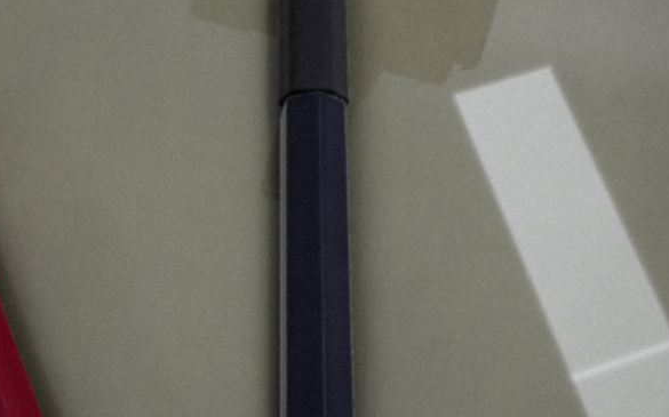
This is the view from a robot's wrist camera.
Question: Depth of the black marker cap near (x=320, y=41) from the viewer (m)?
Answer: About 0.142 meters.

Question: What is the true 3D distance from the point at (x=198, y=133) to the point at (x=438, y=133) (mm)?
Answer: About 40 millimeters.

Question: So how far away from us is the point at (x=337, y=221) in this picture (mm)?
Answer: About 134 millimeters.

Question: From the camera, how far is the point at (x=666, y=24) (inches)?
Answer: About 6.2 inches.

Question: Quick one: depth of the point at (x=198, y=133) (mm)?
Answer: About 149 millimeters.

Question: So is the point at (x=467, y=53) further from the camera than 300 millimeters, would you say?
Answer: No.

